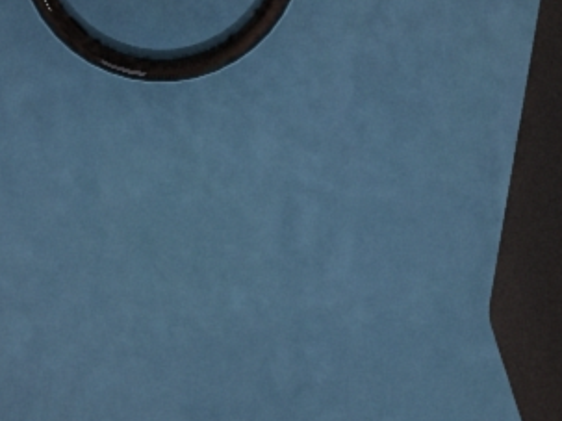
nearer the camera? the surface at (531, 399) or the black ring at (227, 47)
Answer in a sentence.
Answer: Between the surface at (531, 399) and the black ring at (227, 47), the one that comes first in depth is the surface at (531, 399).
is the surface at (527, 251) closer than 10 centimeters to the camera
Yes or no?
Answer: yes
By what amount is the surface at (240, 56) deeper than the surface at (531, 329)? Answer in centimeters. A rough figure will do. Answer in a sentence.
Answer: Measured from the camera, the surface at (240, 56) sits behind the surface at (531, 329) by 4 centimeters.
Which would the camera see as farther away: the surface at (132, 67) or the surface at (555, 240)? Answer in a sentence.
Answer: Of the surface at (132, 67) and the surface at (555, 240), the one sitting further away is the surface at (132, 67).
